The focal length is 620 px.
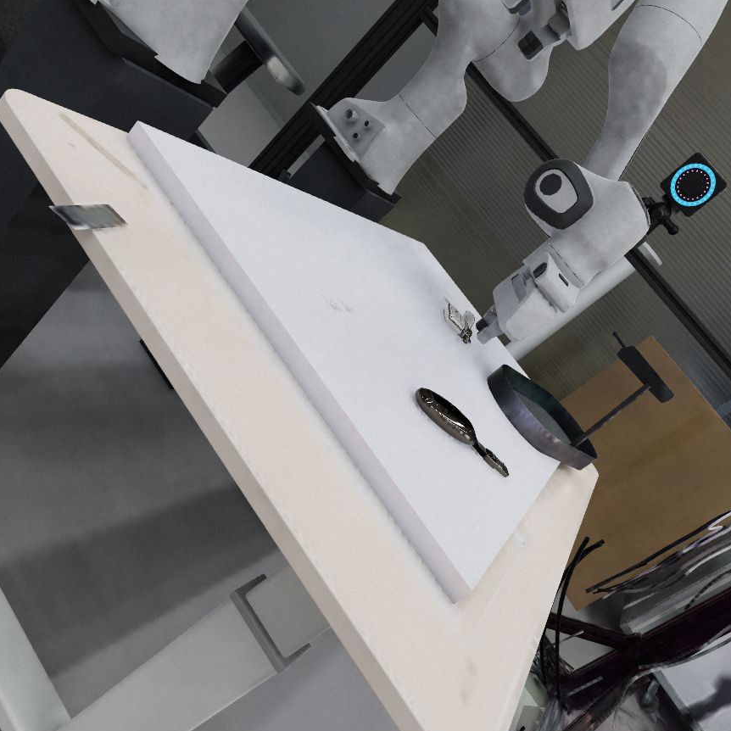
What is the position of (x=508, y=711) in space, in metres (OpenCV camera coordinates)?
(0.104, 0.250, 0.436)

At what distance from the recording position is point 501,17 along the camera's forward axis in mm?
1102

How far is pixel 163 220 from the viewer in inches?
21.26

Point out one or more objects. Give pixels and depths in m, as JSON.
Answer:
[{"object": "white board", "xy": [287, 259], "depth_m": 0.640}, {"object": "black key holder stand", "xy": [543, 419], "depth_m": 1.055}, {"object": "black key fob", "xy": [457, 430], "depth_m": 0.650}]

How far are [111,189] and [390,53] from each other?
6.406 ft

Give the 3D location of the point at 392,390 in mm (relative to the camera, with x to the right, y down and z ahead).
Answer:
(27, 25, 620)

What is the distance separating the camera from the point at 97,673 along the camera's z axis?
34.74 inches

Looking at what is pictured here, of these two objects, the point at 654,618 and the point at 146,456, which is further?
the point at 654,618

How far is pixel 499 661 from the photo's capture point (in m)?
0.471

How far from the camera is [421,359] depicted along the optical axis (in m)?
0.762

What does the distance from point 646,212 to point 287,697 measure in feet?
3.258

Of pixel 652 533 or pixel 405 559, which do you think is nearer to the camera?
pixel 405 559

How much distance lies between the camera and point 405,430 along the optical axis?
1.899 ft

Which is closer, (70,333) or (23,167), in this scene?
(23,167)

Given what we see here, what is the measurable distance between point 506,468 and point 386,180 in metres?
0.725

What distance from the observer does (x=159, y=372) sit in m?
1.442

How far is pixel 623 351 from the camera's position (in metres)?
0.835

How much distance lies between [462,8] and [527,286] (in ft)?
1.784
